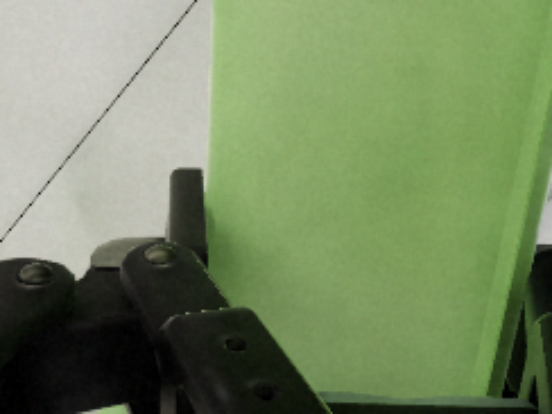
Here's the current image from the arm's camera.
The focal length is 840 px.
**Estimate depth: the spot at x=161, y=73. Measure in centimeters. No need to be exact.**
About 69 centimetres.

**How far back from the lens is the spot at x=347, y=351 in centimeters? No need to be exact.**
About 15 centimetres.

**What's the length of the vector from the spot at x=150, y=168 to the spot at x=164, y=55 in centimeters? No need to be exact.**
About 9 centimetres.

**Given the spot at x=150, y=168 and the spot at x=492, y=98, return the one closer to the camera.**
The spot at x=492, y=98.

**How far does the camera sit from the spot at x=489, y=358 in centimeters? No need to be exact.**
About 14 centimetres.

**Depth estimate for the spot at x=164, y=55, please. Measure in centimeters. No need to be exact.**
About 69 centimetres.

